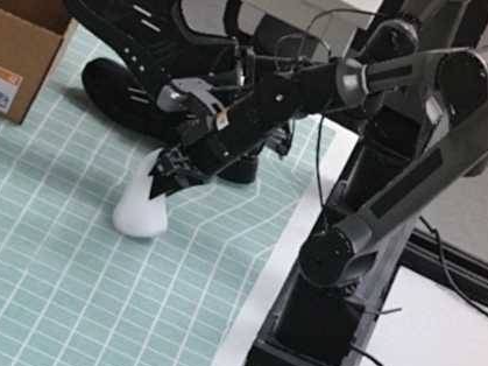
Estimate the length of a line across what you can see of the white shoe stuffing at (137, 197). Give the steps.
True span ≈ 8.6 cm
Edge pixels: (136, 165), (140, 236)
Span in pixels = √((140 − 136)² + (236 − 165)²) = 71 px
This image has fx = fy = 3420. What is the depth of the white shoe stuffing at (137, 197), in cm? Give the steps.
Distance from the camera = focal length × true span ÷ span in pixels = 3420 × 8.6 ÷ 71 = 414.3 cm
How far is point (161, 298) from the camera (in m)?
4.035
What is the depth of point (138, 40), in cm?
425.3
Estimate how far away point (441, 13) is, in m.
4.502
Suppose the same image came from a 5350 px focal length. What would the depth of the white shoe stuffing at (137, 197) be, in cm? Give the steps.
Distance from the camera = focal length × true span ÷ span in pixels = 5350 × 8.6 ÷ 71 = 648.0 cm
